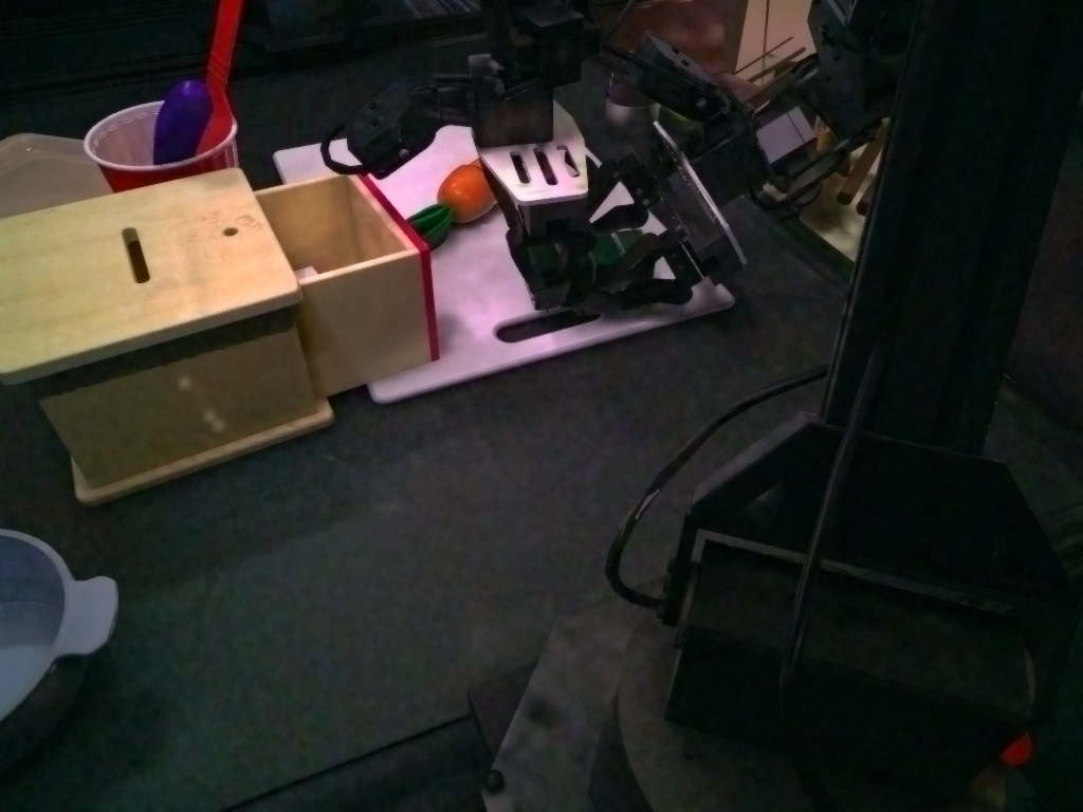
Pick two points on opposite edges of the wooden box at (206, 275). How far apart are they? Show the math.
True size: about 18.2 cm
Edges: (184, 177), (246, 455)
Size in pixels = sqrt((246 - 184)^2 + (455 - 177)^2) = 285 px
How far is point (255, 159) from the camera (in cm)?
74.7
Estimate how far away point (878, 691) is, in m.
0.211
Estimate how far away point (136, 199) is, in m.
0.490
